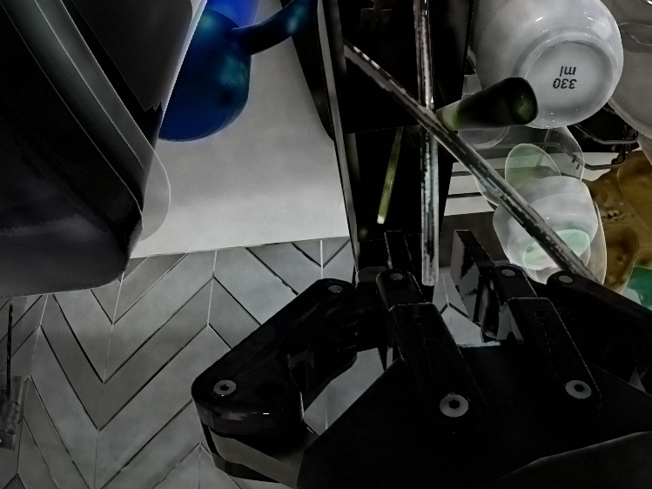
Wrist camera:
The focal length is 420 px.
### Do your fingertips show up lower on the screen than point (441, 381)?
No

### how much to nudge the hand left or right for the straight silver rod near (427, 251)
Right: 3 mm

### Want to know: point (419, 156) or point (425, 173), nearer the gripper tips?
Point (425, 173)

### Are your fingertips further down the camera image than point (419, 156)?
Yes

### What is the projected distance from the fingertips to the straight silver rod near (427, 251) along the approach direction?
11 mm

